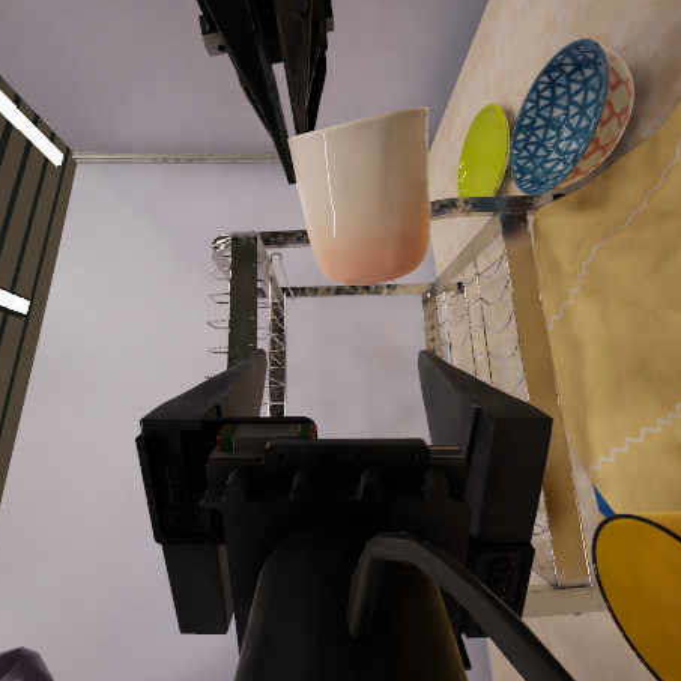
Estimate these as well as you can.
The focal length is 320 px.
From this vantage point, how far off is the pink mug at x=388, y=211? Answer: roughly 17.8 cm
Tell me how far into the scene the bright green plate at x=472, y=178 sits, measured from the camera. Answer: roughly 54.4 cm
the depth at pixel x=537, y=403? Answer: roughly 30.5 cm
